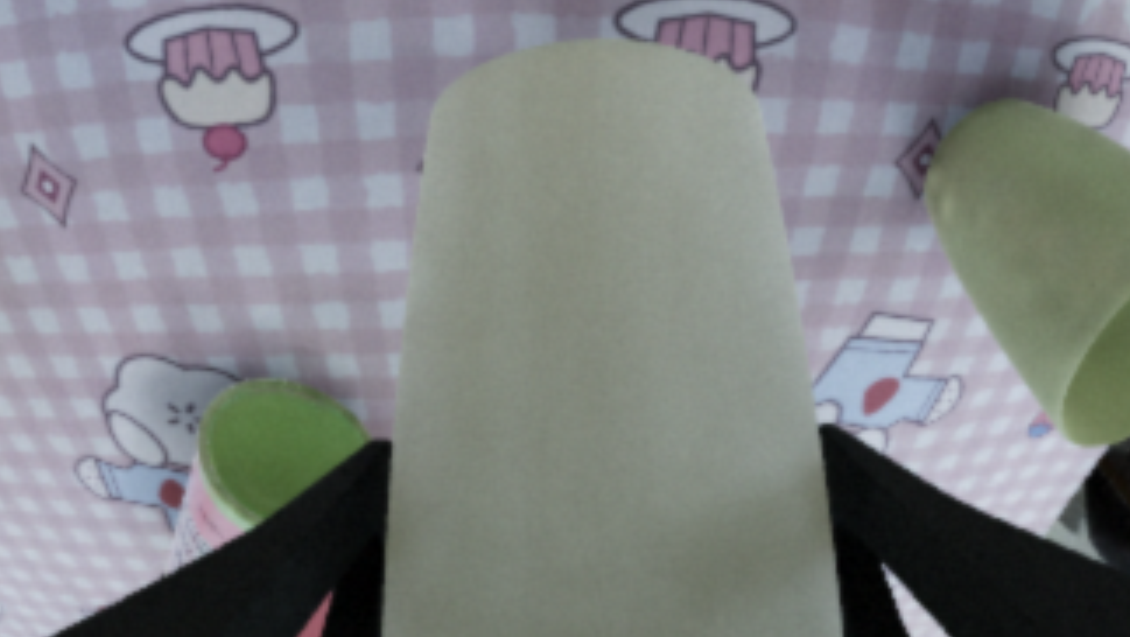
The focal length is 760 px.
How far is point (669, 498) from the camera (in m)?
0.075
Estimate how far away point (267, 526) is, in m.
0.076
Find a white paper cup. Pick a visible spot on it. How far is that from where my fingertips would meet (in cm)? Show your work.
Where the fingertips would meet: pixel (604, 467), depth ≈ 11.3 cm
White paper cup: pixel (592, 568), depth ≈ 7.1 cm
Forward = object depth - fingertip depth = 7.1 - 11.3 = -4.2 cm
Right of the fingertips ≈ -0.1 cm
Down from the fingertips ≈ -0.1 cm
Straight-line distance = √(forward² + right² + down²) = √((-4.2)² + (-0.1)² + (-0.1)²) = 4.2 cm
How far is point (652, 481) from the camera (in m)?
0.075
